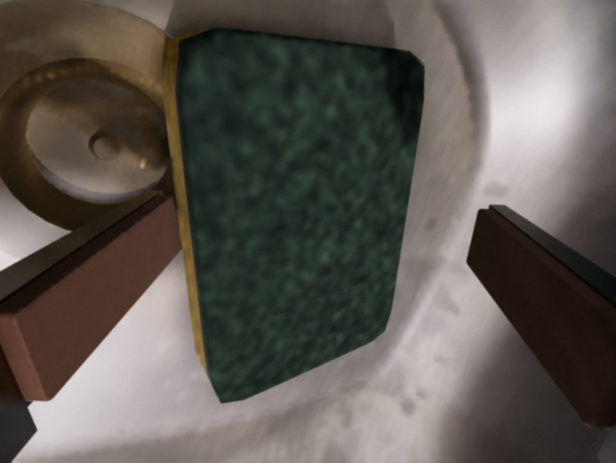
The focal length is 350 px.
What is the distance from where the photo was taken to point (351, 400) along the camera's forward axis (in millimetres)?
188

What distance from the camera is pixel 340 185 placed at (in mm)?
104

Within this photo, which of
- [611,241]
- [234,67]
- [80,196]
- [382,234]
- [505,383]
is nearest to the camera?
[234,67]

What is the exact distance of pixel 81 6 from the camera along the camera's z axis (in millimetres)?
76

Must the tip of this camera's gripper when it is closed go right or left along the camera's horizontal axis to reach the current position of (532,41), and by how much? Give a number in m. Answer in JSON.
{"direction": "right", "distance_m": 0.086}

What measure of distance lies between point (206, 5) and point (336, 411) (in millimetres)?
186

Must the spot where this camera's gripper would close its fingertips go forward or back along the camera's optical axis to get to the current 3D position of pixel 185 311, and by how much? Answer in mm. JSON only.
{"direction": "forward", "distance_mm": 32}

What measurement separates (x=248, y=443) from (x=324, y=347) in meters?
0.071

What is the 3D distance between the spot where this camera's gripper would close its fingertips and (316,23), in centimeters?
6.6

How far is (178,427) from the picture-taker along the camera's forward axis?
0.441 ft

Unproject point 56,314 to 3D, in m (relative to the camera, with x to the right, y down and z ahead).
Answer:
(-0.035, 0.011, 0.049)

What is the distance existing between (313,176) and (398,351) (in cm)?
13.6

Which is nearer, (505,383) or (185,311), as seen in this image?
(185,311)

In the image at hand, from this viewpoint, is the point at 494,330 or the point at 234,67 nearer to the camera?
the point at 234,67

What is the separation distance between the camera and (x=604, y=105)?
145 mm

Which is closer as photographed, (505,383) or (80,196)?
(80,196)

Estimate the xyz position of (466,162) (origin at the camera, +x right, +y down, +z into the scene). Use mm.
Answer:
(79, -34, 170)

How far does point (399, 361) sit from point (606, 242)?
0.383ft

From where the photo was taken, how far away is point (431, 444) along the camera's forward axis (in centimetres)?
18.5

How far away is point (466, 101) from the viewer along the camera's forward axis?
154 millimetres

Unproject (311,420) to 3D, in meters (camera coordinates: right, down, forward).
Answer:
(0.002, 0.098, 0.179)

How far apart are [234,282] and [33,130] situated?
6.3 centimetres

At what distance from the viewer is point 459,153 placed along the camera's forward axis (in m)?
0.164

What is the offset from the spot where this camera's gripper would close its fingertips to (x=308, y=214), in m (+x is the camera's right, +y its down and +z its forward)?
(-0.004, -0.004, 0.015)

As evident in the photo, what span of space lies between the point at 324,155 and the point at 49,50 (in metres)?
0.066

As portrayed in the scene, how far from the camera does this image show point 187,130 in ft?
0.252

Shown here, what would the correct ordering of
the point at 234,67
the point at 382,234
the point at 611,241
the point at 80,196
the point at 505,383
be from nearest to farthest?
the point at 234,67 < the point at 80,196 < the point at 382,234 < the point at 611,241 < the point at 505,383
